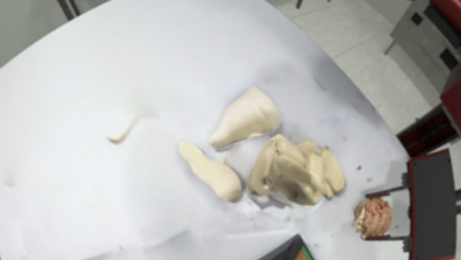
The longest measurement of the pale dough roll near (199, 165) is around 139 mm.
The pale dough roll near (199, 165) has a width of 42 mm.
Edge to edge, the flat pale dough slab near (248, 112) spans 74 mm.
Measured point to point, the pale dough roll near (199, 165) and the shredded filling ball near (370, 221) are 302 mm apart.
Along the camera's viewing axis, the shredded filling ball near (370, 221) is 271 mm out.
